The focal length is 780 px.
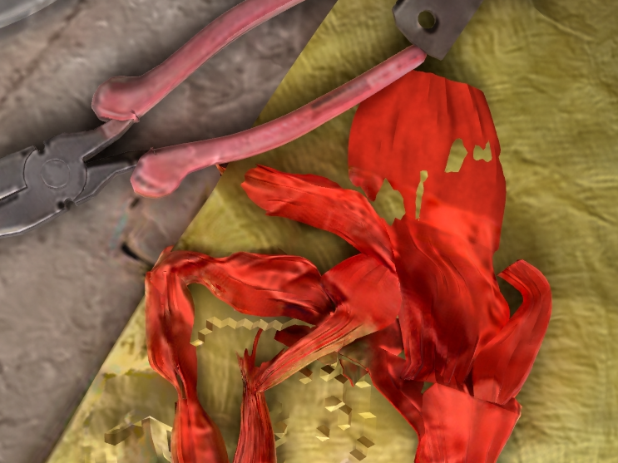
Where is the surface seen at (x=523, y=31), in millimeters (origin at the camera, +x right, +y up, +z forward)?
(92, 86, 336)

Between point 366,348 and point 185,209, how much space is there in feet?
0.297

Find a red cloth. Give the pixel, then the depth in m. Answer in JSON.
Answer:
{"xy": [424, 283], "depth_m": 0.304}

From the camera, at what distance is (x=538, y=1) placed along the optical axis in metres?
0.338

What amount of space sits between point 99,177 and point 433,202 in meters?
0.134

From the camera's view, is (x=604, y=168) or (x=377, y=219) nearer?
(x=377, y=219)

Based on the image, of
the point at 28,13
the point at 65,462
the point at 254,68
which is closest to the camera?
the point at 65,462

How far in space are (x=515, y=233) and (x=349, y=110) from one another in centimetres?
8.6

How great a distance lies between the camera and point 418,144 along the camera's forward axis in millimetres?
322

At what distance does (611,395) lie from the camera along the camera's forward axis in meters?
0.325

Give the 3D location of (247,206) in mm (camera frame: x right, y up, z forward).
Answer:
(-24, 10, 305)

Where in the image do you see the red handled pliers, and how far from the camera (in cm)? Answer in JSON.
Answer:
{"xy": [58, 183], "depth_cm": 29.1}

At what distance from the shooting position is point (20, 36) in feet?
1.010

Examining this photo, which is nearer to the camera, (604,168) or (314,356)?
(314,356)

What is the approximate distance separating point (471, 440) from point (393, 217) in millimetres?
91

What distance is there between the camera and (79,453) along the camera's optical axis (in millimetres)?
276

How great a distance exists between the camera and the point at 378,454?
0.305 metres

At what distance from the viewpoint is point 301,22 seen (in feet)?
1.078

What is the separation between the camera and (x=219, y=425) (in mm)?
299
